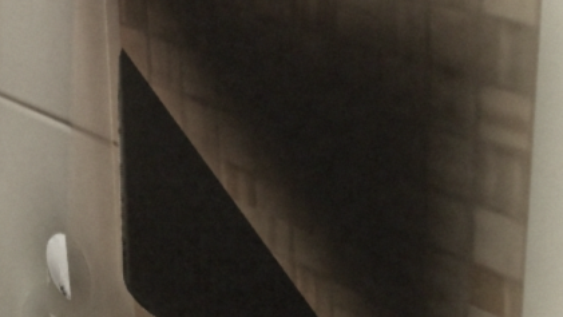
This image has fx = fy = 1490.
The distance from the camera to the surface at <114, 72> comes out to 102cm.
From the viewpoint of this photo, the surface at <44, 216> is 114cm away.
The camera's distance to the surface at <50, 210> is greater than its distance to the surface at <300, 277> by 20cm.
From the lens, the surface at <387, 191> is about 85cm away.
